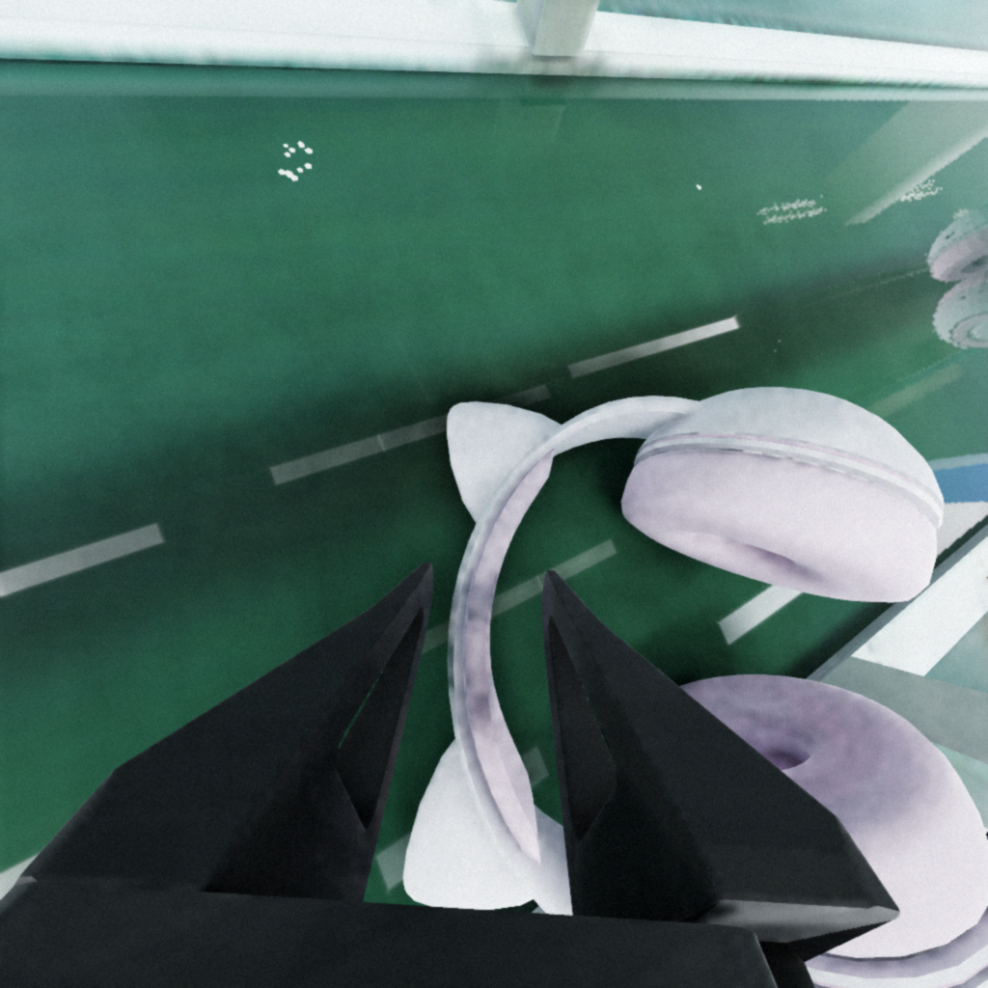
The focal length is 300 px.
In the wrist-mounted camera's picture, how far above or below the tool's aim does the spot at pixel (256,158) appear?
151 mm up.
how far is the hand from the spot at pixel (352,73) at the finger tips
About 273 mm straight-line.
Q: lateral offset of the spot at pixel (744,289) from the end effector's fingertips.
173 mm right, roughly.
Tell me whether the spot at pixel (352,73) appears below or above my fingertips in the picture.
The spot at pixel (352,73) appears above the fingertips in the picture.
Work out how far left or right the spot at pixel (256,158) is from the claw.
For the spot at pixel (256,158): 115 mm left.
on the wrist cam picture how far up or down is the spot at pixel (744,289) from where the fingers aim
Go 105 mm up.
